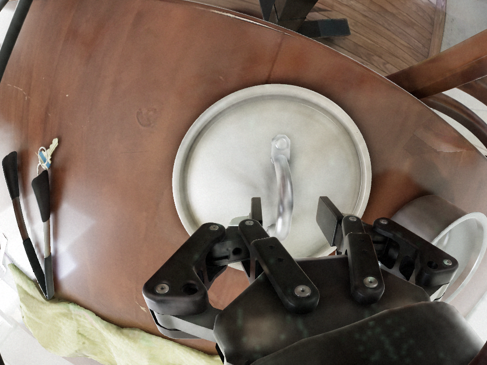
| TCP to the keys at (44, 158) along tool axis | 0.039 m |
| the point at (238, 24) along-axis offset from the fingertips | 0.046 m |
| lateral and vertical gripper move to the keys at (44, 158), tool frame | left 0.281 m, then up 0.033 m |
